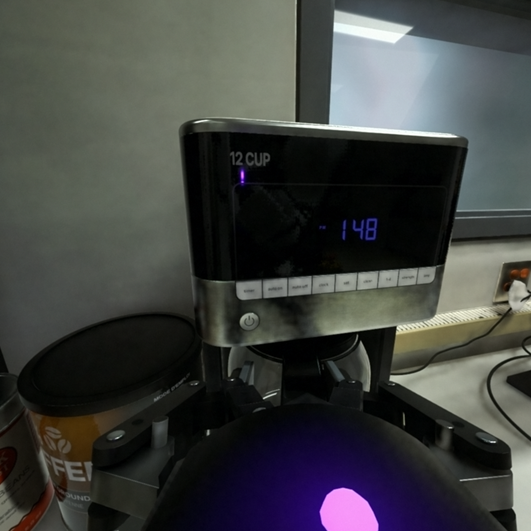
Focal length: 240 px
In gripper-forward terms, how far away is the spot at (91, 263) from the tips, in metres?
0.160

How far ahead of the fingertips, in the direction they point, is the spot at (90, 40), in metres?
0.071

What left/right and up/down correction puts the spot at (90, 40) dead ahead of the jaws, in metres? Use signs: + is right and down.
(-0.227, -0.353)

